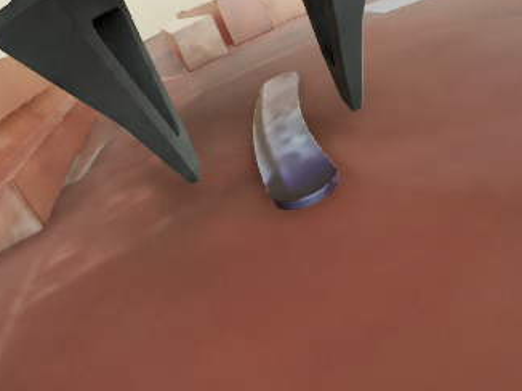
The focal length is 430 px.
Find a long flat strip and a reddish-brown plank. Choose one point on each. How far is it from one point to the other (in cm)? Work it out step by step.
Long flat strip: pixel (289, 149), depth: about 14.4 cm
Reddish-brown plank: pixel (28, 202), depth: about 17.4 cm
Gap across the image: about 13.3 cm
Depth gap = 17.4 - 14.4 = 3.0 cm
Distance = sqrt(gap across the image^2 + depth gap^2) = sqrt(13.3^2 + 3.0^2) = 13.6 cm
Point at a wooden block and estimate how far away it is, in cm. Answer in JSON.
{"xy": [183, 34], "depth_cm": 38.0}
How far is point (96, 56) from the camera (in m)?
0.088
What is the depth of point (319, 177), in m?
0.120
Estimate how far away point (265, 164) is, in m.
0.141
